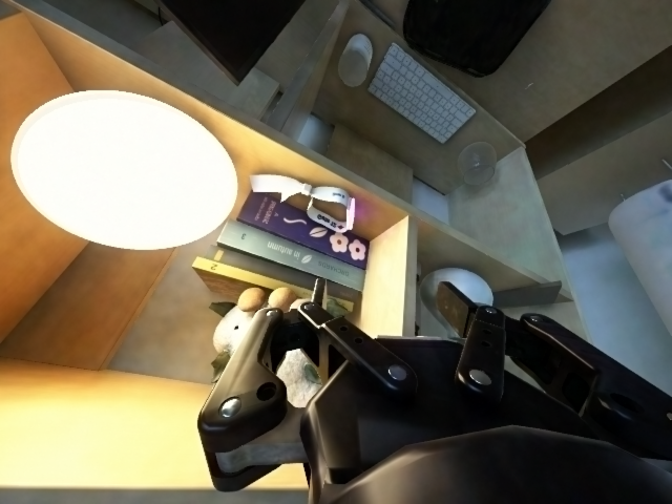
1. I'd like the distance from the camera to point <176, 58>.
0.463 m
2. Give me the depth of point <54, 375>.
0.210 m
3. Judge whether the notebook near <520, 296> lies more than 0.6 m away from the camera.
no
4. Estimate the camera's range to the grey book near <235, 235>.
0.254 m
